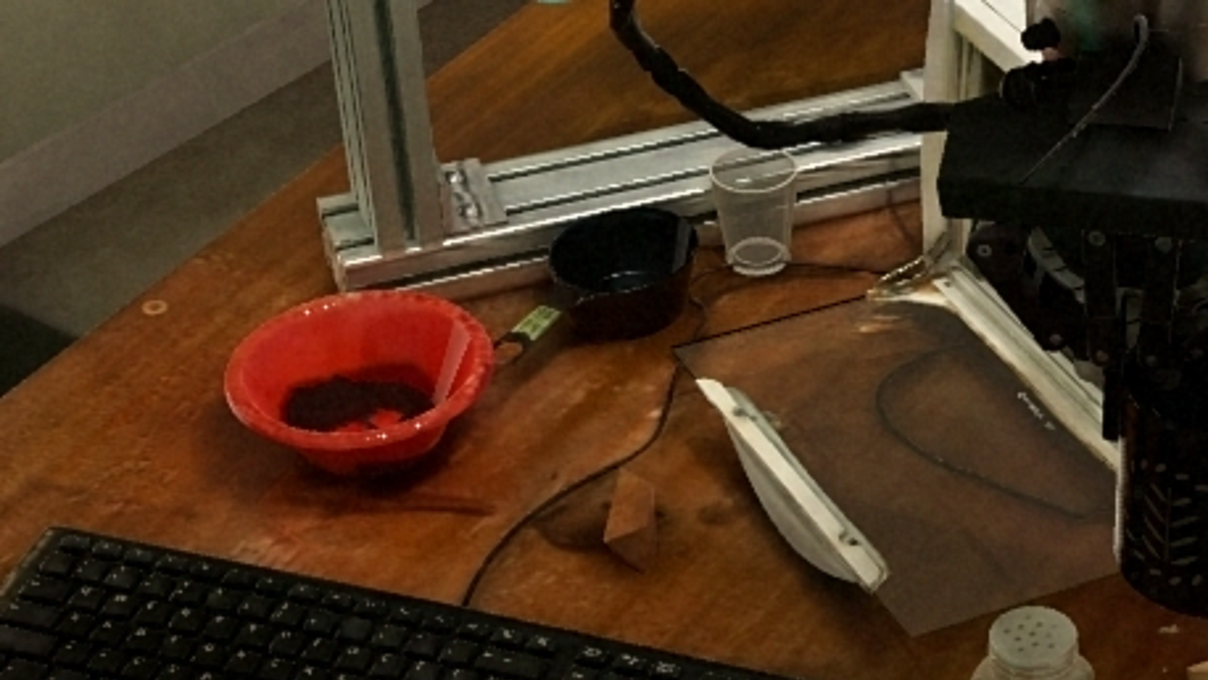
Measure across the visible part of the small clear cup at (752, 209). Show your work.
Physical size ~ 4.5 cm
Edges: (717, 209), (793, 209)
Size in pixels = 793 - 717 = 76 px
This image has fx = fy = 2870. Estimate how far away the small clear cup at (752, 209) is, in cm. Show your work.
Distance = focal length * physical size / size in pixels = 2870 * 4.5 / 76 = 169.9 cm
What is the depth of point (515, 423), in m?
1.598
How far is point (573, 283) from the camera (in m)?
1.683
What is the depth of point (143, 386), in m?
1.637
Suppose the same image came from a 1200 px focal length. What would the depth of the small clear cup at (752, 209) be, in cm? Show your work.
Distance = focal length * physical size / size in pixels = 1200 * 4.5 / 76 = 71.1 cm
